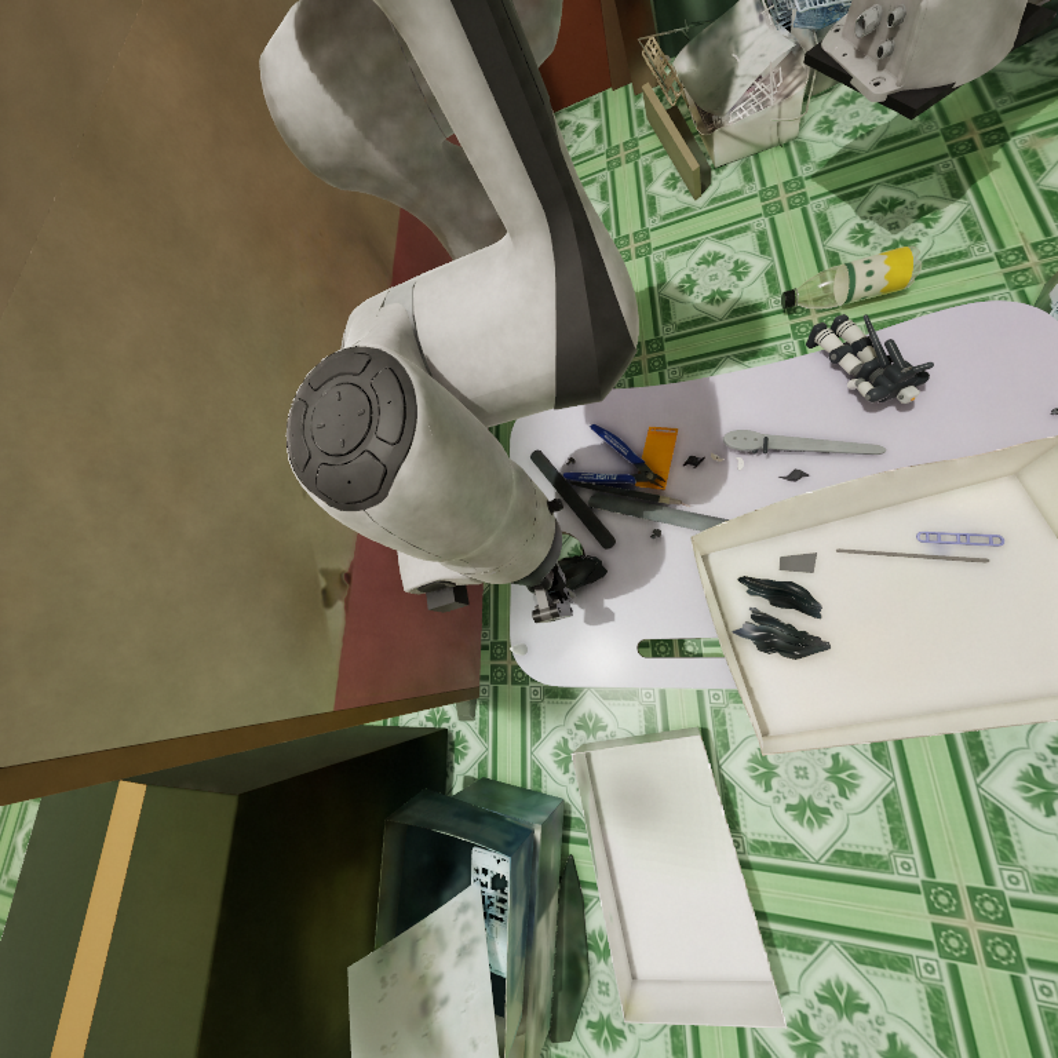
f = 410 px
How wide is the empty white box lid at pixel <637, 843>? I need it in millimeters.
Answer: 206
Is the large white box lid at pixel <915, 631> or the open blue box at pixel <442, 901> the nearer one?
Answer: large white box lid
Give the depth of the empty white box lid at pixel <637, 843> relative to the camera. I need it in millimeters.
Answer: 641
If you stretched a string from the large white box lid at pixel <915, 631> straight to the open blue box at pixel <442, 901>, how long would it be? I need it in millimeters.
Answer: 661
